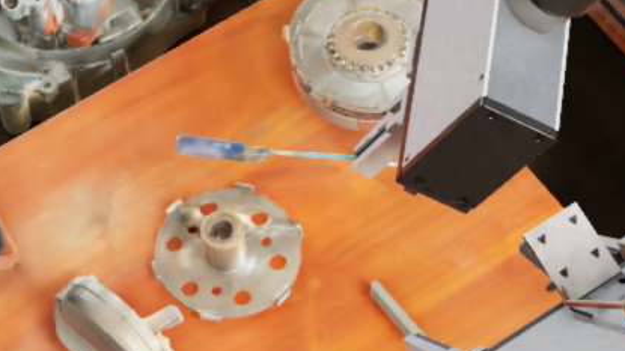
What depth does the camera see the round metal clutch located at (386, 89) at? Report lengths in metres. No need to be exact.
Answer: 1.3 meters.
Say the depth of the blue handled screwdriver located at (195, 149). Report lengths in metres. No need to be exact.
Answer: 1.2 meters.
Guess how far the grey round plate located at (225, 261) is from the lens. Report lengths in metres. No need to be exact.
Answer: 1.3 meters.
Distance of the spot at pixel (98, 54) from the lens? Report lengths in metres. No need to be exact.
Answer: 1.4 meters.
So is the spot at pixel (222, 143) further from the camera than 0.58 meters, would you say?
Answer: Yes.
